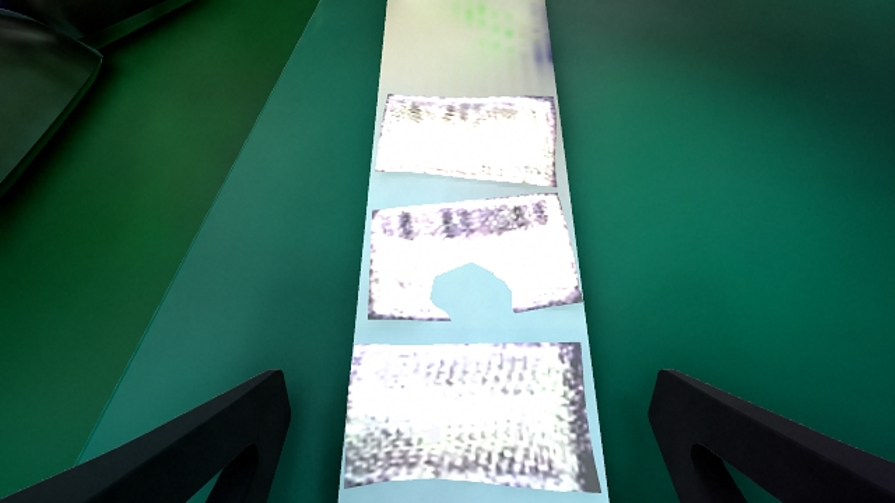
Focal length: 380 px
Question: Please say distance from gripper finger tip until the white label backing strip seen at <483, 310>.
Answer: About 0.9 inches

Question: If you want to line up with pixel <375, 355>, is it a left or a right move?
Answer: Left

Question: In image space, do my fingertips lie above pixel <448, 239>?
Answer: No

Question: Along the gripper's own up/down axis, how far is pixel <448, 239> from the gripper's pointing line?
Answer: Up: 0.9 inches

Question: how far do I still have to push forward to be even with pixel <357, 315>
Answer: About 0.8 inches

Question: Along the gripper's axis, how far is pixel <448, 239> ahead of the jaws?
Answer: About 1.4 inches

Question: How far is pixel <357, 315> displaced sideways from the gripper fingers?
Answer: Left: 1.2 inches

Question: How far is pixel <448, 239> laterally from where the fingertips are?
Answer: Left: 0.2 inches

